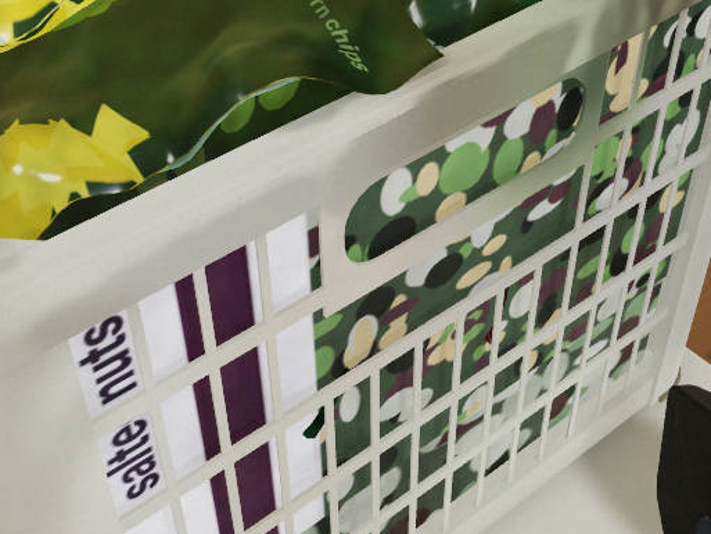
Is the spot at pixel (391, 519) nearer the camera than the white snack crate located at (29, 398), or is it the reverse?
The white snack crate located at (29, 398).

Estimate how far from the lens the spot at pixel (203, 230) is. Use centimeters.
Close to 24.0 centimeters.

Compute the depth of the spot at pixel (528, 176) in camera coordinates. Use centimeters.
About 32.6 centimeters from the camera.

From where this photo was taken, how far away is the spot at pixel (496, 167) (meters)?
The camera is 0.327 meters from the spot at pixel (496, 167).

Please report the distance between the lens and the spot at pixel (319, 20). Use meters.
Close to 0.272 meters.

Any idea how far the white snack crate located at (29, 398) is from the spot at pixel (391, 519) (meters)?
Straight line: 0.215 meters.

